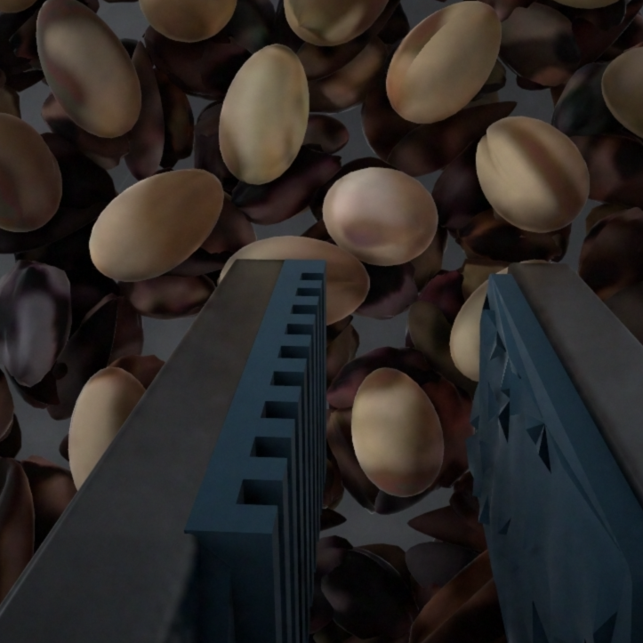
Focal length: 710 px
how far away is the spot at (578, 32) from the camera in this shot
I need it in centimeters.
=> roughly 10.5 cm
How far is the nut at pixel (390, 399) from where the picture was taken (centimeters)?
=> roughly 8.7 cm
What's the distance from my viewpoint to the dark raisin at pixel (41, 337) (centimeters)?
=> roughly 9.5 cm
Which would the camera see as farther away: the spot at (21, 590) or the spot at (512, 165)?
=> the spot at (512, 165)
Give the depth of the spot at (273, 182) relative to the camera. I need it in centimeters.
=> roughly 10.3 cm
